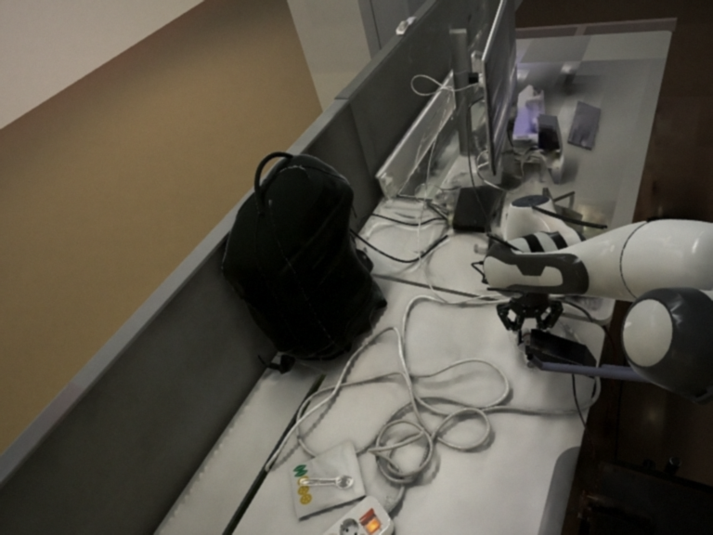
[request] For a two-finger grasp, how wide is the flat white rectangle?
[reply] about 6in
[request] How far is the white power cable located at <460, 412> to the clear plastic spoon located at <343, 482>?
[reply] about 11in
